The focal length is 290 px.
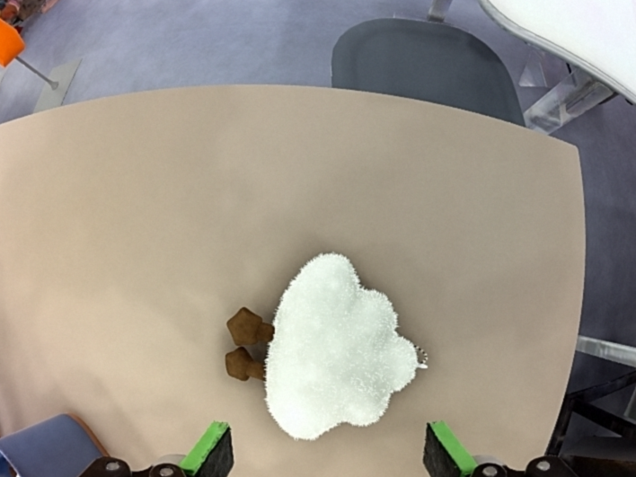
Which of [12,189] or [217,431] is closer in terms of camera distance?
[217,431]

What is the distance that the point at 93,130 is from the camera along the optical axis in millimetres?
192

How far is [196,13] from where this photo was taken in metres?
1.199

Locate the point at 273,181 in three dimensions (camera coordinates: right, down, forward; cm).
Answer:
(-2.8, -3.6, 18.2)

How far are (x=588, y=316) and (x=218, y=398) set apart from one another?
165.5cm

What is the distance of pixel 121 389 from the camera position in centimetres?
17.0

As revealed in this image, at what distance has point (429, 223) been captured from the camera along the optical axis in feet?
0.578

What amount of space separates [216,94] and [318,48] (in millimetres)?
1216

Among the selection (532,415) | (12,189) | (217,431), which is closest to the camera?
(217,431)

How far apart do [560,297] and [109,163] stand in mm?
370

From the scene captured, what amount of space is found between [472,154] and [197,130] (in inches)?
7.71

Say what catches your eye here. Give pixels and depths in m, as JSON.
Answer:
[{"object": "white cloud plush", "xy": [320, 378], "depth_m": 0.130}]

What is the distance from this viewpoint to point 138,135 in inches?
7.44

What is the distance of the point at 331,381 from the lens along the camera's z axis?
13.0cm

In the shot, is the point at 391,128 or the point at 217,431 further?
the point at 391,128

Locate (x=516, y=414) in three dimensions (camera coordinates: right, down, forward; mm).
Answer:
(151, 136, 160)

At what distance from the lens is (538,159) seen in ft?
0.585

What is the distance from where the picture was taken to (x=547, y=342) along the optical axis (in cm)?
16.5
